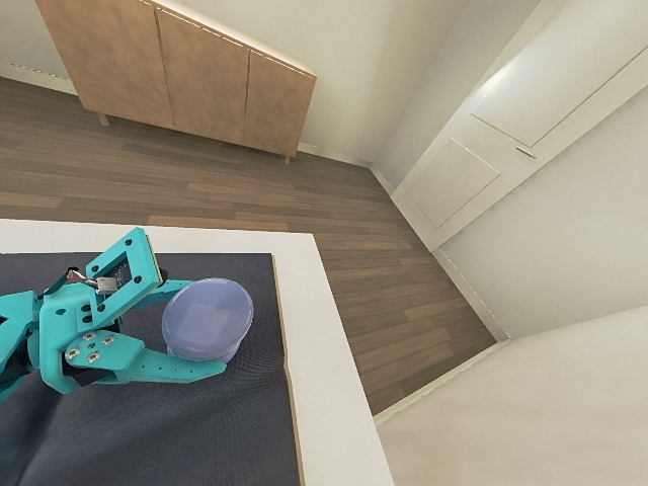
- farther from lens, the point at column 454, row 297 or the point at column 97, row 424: point at column 454, row 297
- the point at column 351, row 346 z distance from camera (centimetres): 104.2
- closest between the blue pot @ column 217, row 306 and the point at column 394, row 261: blue pot @ column 217, row 306
